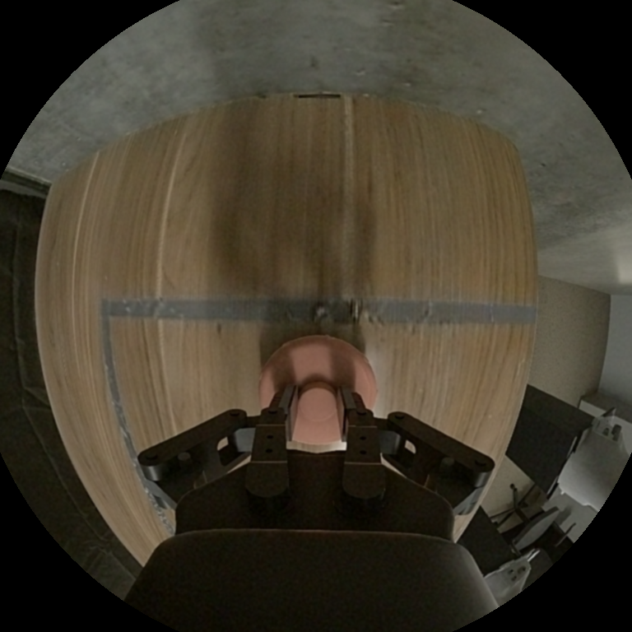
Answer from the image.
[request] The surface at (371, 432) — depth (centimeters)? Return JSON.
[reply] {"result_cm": 8.3}
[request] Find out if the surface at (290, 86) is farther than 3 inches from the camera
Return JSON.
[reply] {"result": true}
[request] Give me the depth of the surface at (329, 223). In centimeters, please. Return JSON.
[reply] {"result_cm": 18.1}
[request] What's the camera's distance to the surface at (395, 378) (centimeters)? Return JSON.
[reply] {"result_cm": 19.0}
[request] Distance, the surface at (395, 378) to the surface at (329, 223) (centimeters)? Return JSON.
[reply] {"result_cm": 14.0}
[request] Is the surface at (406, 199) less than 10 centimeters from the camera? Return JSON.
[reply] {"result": false}
